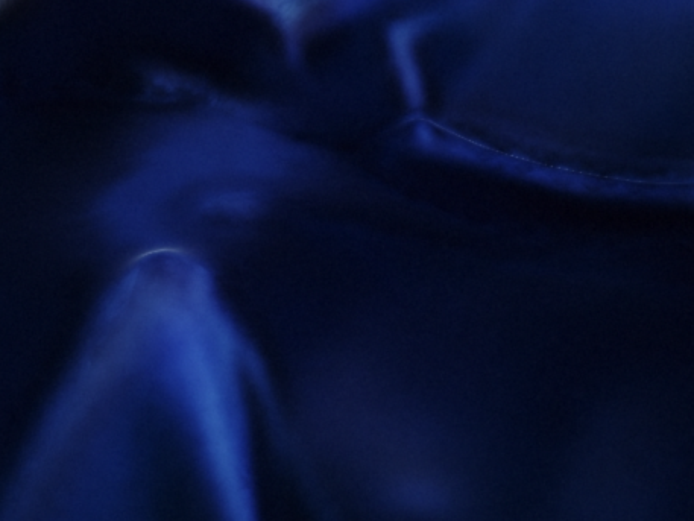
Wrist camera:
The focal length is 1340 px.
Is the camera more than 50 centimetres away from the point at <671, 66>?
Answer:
Nope
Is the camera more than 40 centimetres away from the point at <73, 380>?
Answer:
Nope
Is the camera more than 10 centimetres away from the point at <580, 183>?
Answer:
Yep
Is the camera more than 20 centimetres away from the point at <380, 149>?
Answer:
Yep
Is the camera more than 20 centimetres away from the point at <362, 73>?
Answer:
Yep
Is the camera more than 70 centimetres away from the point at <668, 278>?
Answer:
Nope
